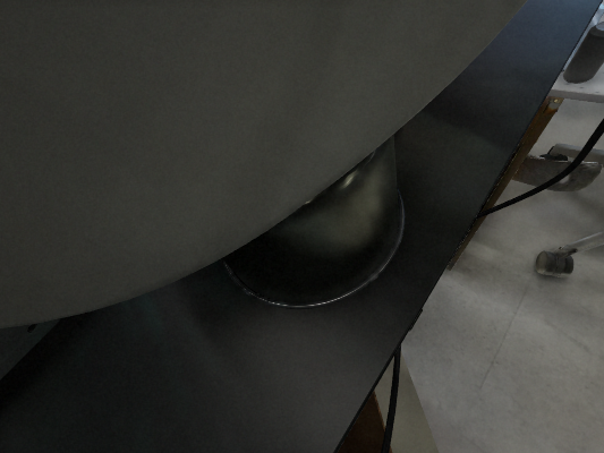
From the viewpoint of this photo, the spot at (71, 30) is 2cm away.
When the chair at (554, 261) and the dark grey small cylinder at (578, 70) are compared by distance to the camera, the closer is the dark grey small cylinder.
The distance from the camera to the spot at (122, 284) is 5cm.
The real-world distance between the spot at (571, 275) and the spot at (183, 396) is approximately 97cm.
